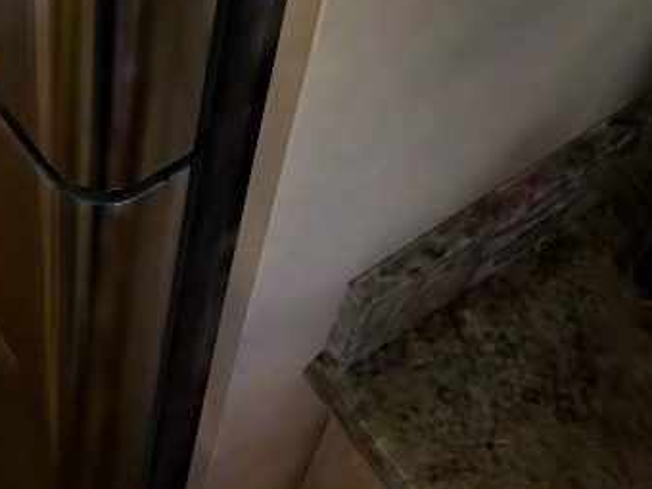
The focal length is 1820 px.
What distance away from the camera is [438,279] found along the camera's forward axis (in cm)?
106.2

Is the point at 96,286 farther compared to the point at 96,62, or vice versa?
the point at 96,286

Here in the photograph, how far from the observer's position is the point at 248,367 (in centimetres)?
103.1

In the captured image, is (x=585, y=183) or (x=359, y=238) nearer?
(x=359, y=238)

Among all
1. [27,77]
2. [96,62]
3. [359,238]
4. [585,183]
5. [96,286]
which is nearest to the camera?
[96,62]

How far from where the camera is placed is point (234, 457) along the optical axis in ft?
3.948

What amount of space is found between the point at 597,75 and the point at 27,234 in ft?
1.059

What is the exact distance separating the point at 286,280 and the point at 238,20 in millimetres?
253

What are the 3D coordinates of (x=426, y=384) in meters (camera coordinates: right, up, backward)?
(0.061, -0.085, -1.110)

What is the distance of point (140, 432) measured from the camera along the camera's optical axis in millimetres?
1122

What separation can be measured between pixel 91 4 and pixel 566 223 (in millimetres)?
576

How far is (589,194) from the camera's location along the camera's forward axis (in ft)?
3.713

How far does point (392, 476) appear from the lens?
1.094 metres

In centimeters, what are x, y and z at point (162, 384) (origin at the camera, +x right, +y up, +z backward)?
(-9.8, -8.3, -108.2)

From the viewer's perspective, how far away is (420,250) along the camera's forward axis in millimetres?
1027

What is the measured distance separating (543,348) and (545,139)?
158mm

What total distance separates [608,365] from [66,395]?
0.339 metres

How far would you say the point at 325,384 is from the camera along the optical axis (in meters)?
1.111

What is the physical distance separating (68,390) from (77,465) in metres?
0.133

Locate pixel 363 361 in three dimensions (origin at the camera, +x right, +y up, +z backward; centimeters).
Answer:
(2.3, -7.1, -111.1)

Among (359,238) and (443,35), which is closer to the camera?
(443,35)

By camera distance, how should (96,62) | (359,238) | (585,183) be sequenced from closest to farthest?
(96,62), (359,238), (585,183)

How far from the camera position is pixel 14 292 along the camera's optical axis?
38.21 inches
